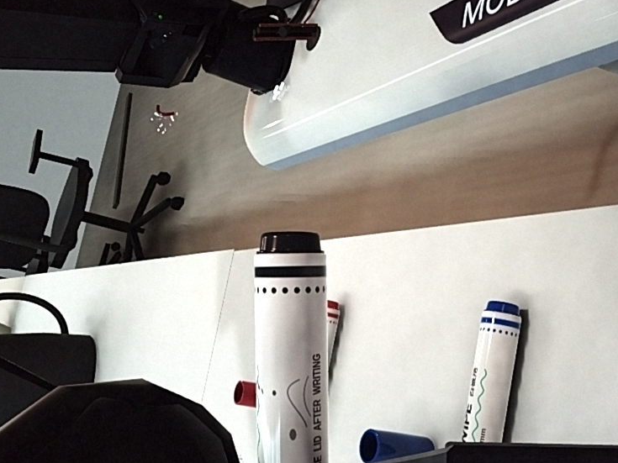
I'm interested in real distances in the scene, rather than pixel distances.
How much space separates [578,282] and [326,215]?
5.986 feet

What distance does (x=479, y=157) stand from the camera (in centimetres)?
152.3

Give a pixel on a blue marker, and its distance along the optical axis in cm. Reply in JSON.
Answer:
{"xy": [488, 371], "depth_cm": 26.6}

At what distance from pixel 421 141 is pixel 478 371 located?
4.958 ft

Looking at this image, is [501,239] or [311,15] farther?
[311,15]

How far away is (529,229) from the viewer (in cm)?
28.7

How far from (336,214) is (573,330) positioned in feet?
5.826

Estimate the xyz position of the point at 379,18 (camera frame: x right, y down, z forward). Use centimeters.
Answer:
(4.5, -13.6, 45.3)

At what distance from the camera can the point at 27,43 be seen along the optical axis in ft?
1.513

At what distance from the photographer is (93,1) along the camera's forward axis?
476mm

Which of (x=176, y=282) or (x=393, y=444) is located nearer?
(x=393, y=444)

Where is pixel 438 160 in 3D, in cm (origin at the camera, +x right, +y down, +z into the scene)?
(30.6, -16.6, 165.5)

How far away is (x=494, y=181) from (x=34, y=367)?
97.6 cm

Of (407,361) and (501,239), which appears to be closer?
(501,239)

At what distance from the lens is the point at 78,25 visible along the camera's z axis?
0.471m

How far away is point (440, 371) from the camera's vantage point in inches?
12.29

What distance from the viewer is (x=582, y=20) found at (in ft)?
1.012

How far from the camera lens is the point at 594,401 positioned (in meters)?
0.238
